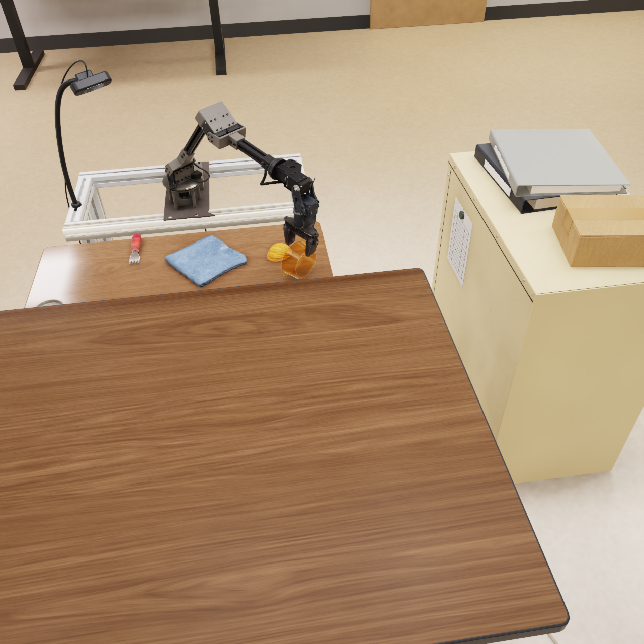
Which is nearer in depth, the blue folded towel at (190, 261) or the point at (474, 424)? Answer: The point at (474, 424) is in front.
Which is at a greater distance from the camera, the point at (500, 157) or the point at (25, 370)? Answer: The point at (500, 157) is the farther one.
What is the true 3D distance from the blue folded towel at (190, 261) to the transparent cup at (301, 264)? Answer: roughly 28.5 centimeters
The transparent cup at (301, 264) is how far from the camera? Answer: Maybe 141.8 centimeters.
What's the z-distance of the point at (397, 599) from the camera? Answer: Its depth is about 79.7 centimeters.
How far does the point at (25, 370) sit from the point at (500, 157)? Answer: About 122.6 centimeters, straight-line.
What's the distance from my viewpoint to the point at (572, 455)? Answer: The point at (572, 455) sits about 170.8 centimeters away.
